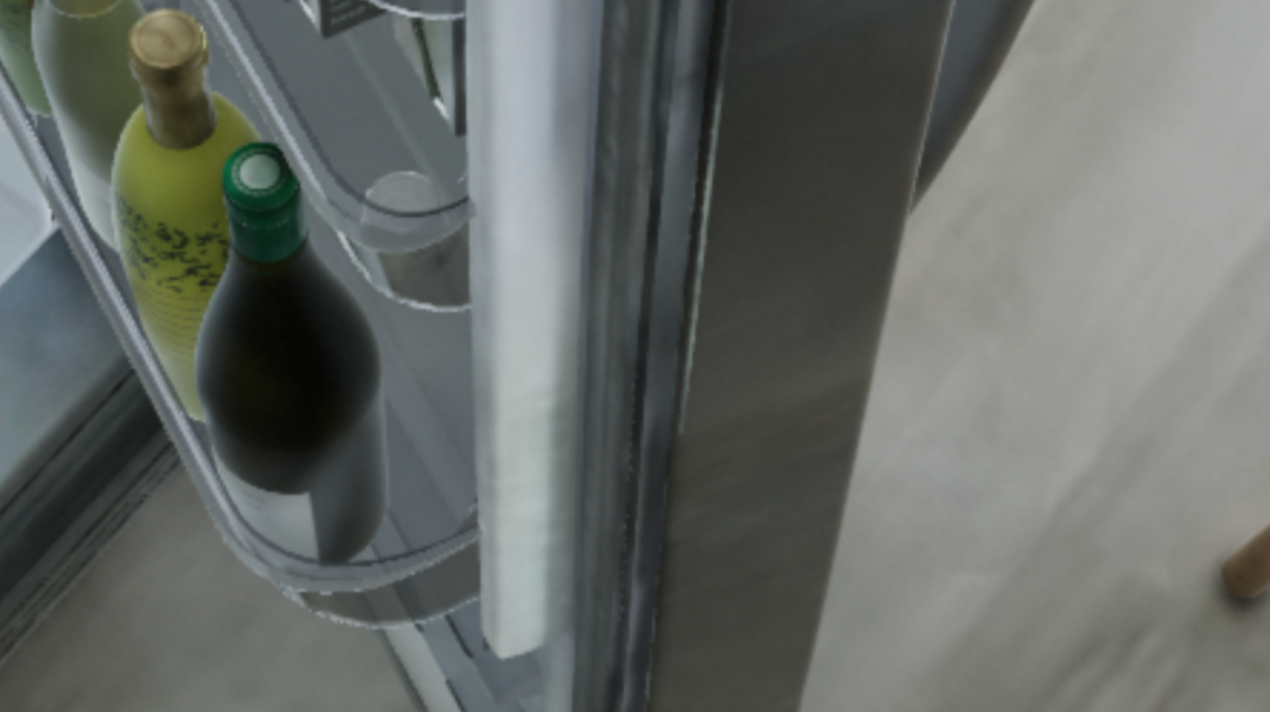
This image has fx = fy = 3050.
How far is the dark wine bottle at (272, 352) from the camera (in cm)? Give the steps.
Real size: about 7.3 cm
Endpoints: (194, 357), (380, 347)
Size in the image = sqrt((380 - 194)^2 + (357 - 347)^2) = 186 px
Depth = focal length * real size / size in the image = 3050 * 7.3 / 186 = 119.7 cm
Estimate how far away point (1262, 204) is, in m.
2.144
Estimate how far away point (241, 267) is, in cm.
112.7
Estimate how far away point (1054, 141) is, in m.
2.172
